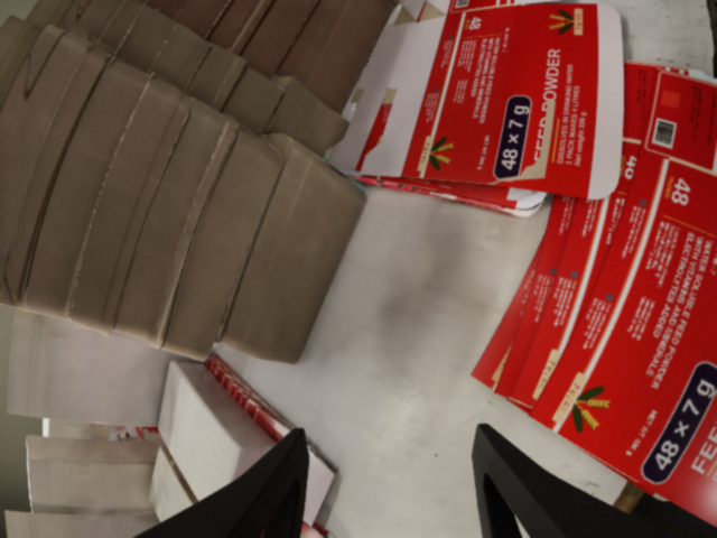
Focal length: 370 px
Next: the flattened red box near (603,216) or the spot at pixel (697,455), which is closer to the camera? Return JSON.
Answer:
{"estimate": "spot at pixel (697,455)"}
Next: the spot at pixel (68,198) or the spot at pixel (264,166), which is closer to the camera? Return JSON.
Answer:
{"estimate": "spot at pixel (68,198)"}
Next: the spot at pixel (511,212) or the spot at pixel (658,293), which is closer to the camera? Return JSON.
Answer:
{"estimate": "spot at pixel (658,293)"}
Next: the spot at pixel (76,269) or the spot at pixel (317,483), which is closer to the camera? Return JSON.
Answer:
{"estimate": "spot at pixel (76,269)"}
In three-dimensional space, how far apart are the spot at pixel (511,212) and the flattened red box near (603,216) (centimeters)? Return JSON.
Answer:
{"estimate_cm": 8.0}
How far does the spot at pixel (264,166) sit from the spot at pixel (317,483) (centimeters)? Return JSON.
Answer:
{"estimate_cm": 32.4}
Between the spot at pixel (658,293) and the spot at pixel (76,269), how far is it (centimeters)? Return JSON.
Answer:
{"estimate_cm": 43.6}
